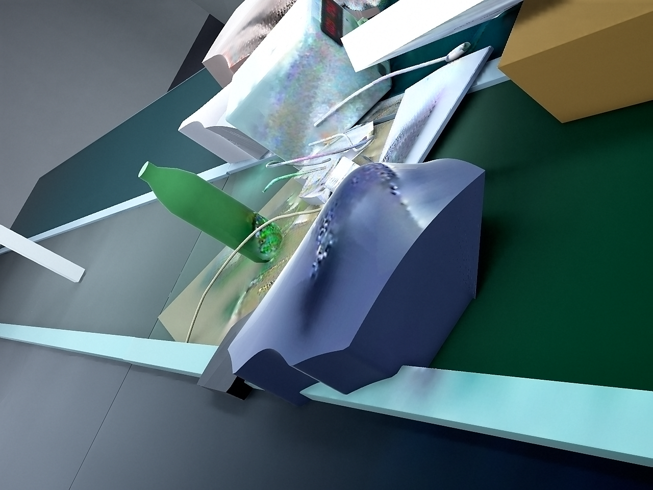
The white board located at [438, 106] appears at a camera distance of 98.7 cm.
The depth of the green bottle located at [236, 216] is 115.8 cm.
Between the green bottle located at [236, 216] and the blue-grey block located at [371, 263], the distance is 44.5 cm.
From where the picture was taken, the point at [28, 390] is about 201.1 cm away.
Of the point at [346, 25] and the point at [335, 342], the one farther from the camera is the point at [346, 25].
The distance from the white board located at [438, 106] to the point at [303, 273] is 31.2 cm.
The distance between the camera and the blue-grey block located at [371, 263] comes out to 75.2 cm.
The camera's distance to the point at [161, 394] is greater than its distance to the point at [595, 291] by 62.7 cm.
